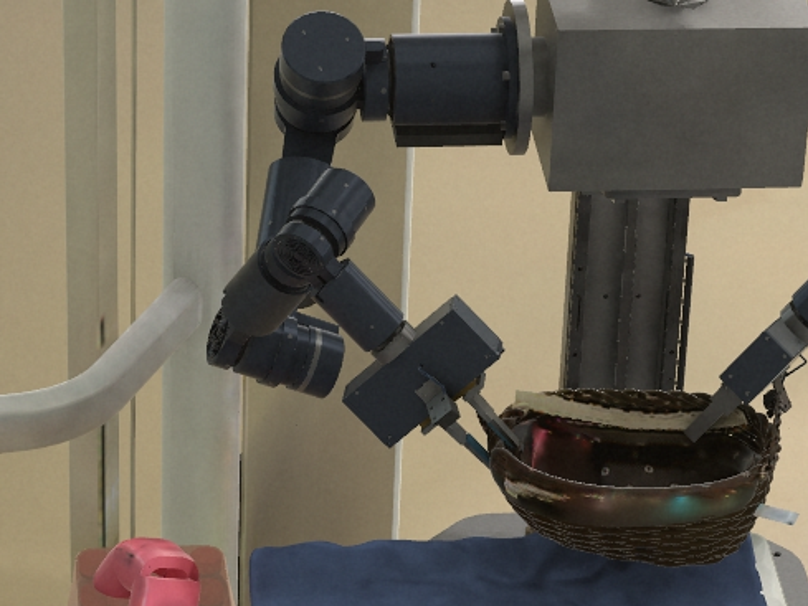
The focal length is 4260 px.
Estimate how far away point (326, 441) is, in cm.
547.6
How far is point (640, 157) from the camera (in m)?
4.781
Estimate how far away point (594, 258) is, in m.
5.171
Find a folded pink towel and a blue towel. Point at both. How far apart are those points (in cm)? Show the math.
Folded pink towel: at (149, 595), depth ≈ 438.7 cm
Blue towel: at (521, 600), depth ≈ 447.2 cm
Gap across the image ≈ 38.3 cm
Depth gap = 447.2 − 438.7 = 8.5 cm
Straight-line distance = √(gap across the image² + depth gap²) = √(38.3² + 8.5²) = 39.2 cm
